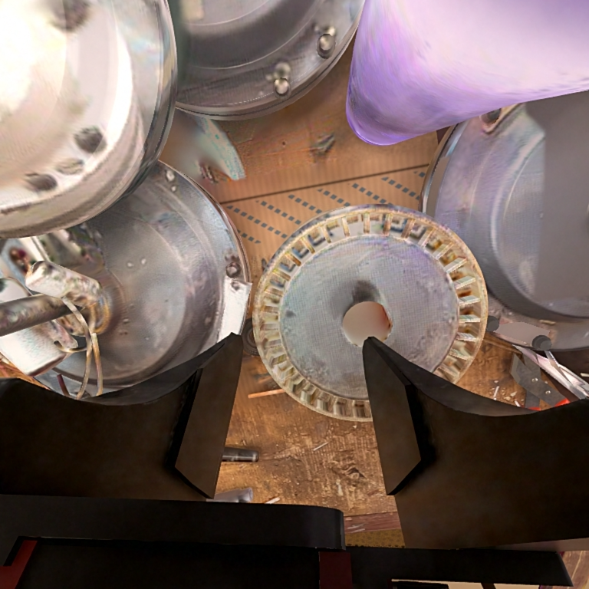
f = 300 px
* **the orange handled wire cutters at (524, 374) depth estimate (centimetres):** 24.7
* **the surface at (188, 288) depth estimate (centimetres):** 18.2
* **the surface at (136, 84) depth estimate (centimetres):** 12.3
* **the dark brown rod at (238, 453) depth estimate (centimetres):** 28.7
